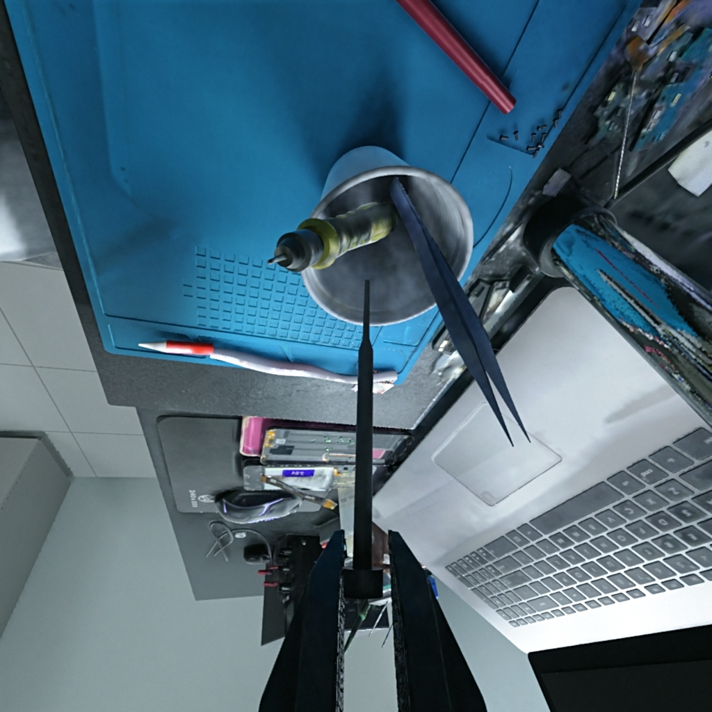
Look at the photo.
the yellow black screwdriver at x=311, y=249 z-depth (cm): 9.3
the dark red rod at x=460, y=55 distance to camera (cm): 14.2
sensor-to-upright pole at x=642, y=277 distance (cm): 15.1
more remote of the teal circuit board at x=649, y=136 and point x=286, y=694: teal circuit board at x=649, y=136
camera-to-point x=649, y=277 distance (cm): 14.9
point x=211, y=84 observed depth (cm): 14.7
